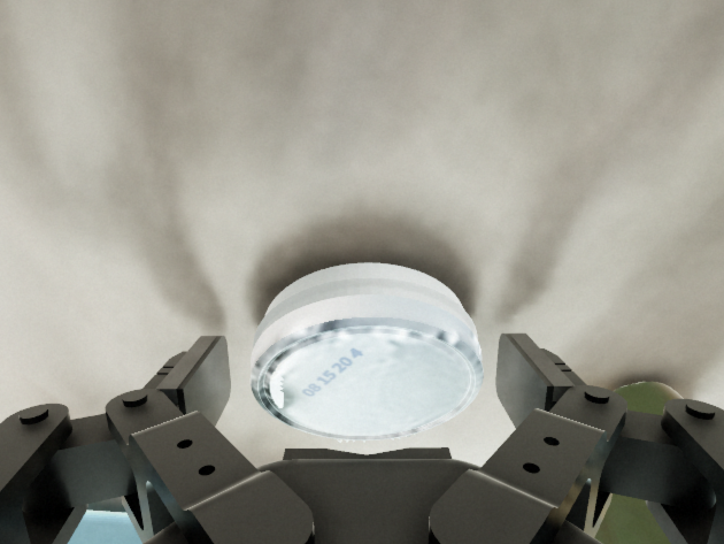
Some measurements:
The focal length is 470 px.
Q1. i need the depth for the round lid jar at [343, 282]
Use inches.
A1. About 4.8 inches from the camera.

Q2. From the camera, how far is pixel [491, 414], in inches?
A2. Close to 7.6 inches.

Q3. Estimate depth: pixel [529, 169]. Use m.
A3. 0.112 meters.

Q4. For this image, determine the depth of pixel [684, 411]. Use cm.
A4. Around 9.6 centimeters.

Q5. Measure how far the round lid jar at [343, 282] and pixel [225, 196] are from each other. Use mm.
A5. It comes to 36 millimeters.

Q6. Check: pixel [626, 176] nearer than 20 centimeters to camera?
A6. yes

